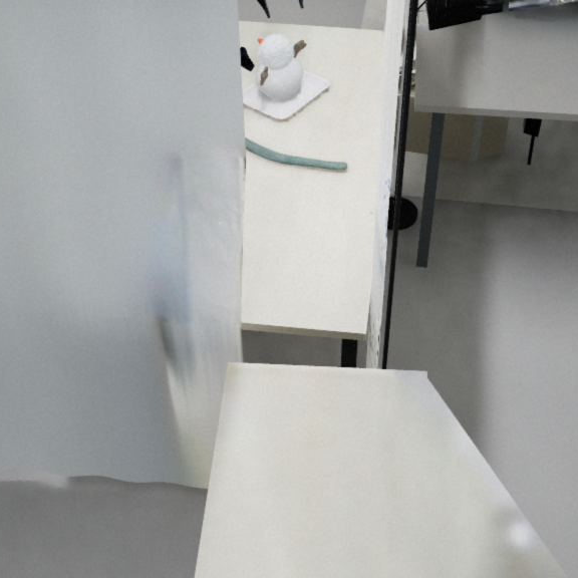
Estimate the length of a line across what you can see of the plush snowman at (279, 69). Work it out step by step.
Actual size ≈ 19.8 cm
Edge pixels: (277, 100), (283, 35)
Size in the image = √((283 − 277)² + (100 − 35)²) = 65 px
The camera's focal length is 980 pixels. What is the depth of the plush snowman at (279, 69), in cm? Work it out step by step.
Distance from the camera = focal length × actual size / size in the image = 980 × 19.8 / 65 = 298.5 cm
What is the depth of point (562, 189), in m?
3.934
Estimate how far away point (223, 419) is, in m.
2.180
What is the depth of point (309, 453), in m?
2.119
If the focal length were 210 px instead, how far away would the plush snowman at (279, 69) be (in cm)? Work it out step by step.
Distance from the camera = focal length × actual size / size in the image = 210 × 19.8 / 65 = 64.0 cm
